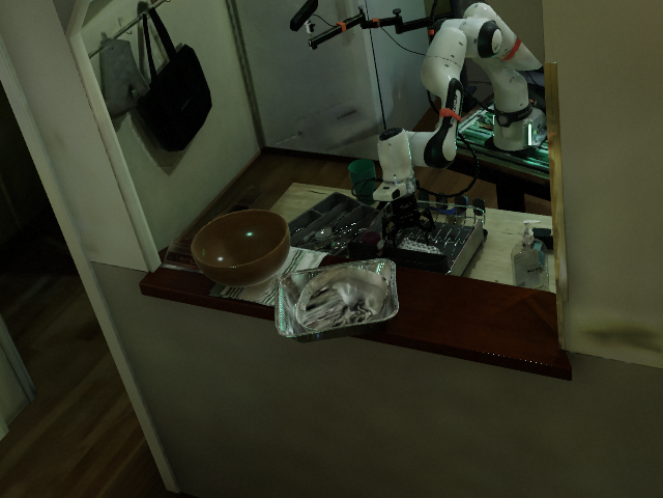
The straight-line distance between pixel (70,7) and the wooden bowl seen at (242,238) is 0.82 metres.
The range from the camera to the foil tray seen at (292,283) is 2.71 metres.
Seen from the camera, the wooden bowl seen at (242,238) lies at a depth of 2.92 metres.
Along the camera's viewing axis, pixel (426,210) is 2.83 metres out.
Along the camera's viewing axis, the grey cutlery tray seen at (334,201) is 3.35 metres out.
Relative to the camera, pixel (359,257) sits at a depth of 2.84 metres.
Along the optical axis, pixel (464,82) is offset behind pixel (363,226) by 0.61 metres.
